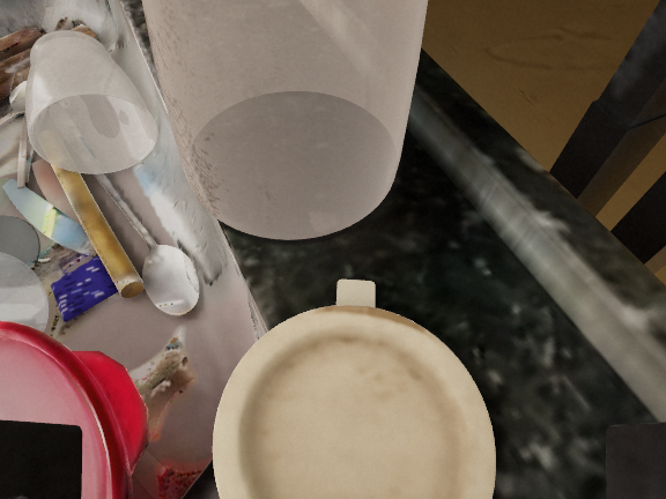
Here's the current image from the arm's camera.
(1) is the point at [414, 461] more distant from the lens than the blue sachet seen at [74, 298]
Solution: nope
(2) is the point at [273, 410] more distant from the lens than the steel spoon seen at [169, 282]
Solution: nope
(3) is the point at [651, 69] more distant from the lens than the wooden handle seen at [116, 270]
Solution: yep
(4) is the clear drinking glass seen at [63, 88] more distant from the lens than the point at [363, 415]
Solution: yep
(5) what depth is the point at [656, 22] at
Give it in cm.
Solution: 37.7 cm
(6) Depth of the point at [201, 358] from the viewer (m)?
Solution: 0.268 m
